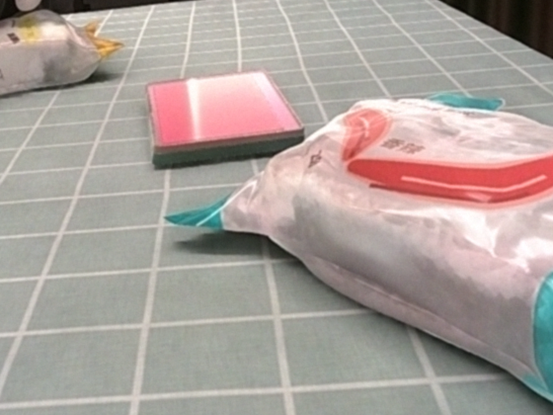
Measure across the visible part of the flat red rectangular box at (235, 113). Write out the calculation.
Real span ~ 8.5 cm
Edges: (148, 124), (291, 106)
Span in the image = sqrt((291 - 148)**2 + (124 - 106)**2) = 144 px
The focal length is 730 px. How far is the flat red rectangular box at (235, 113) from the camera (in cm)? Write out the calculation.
Depth = focal length * real span / span in the image = 730 * 8.5 / 144 = 43.1 cm
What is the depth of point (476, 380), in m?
0.22
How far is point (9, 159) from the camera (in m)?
0.43
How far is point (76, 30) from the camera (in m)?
0.61
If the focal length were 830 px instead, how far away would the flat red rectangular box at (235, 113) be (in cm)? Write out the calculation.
Depth = focal length * real span / span in the image = 830 * 8.5 / 144 = 49.0 cm
